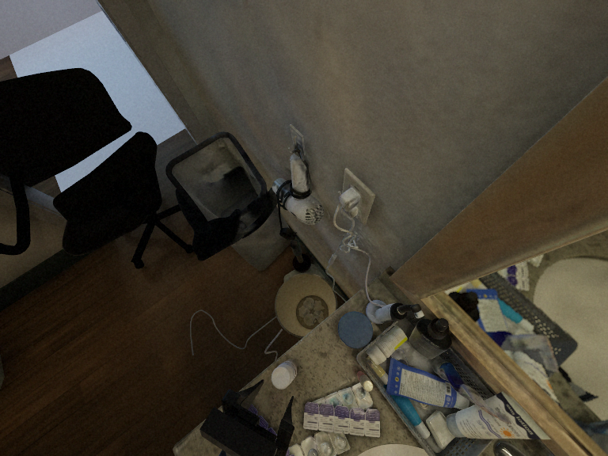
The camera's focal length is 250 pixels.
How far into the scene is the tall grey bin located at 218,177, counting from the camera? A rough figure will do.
119 cm
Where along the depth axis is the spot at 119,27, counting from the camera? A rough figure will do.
91 cm
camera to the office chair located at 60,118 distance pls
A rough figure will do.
104 cm
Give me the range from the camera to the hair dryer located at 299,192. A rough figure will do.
62 cm
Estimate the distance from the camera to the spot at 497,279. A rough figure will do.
28 cm
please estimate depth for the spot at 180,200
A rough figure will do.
97 cm
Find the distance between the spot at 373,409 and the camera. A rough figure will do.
49 cm
